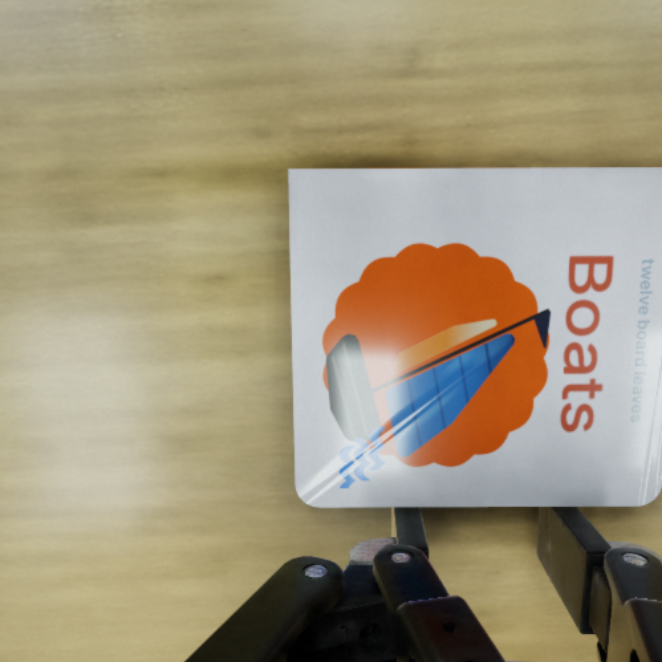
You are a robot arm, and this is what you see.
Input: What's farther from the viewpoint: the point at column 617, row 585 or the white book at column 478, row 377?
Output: white book at column 478, row 377
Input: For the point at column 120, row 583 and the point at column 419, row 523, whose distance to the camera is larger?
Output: point at column 120, row 583
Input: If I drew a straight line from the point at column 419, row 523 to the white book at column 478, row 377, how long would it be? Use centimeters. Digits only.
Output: 4.1
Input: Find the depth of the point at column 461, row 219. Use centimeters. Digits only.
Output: 13.6
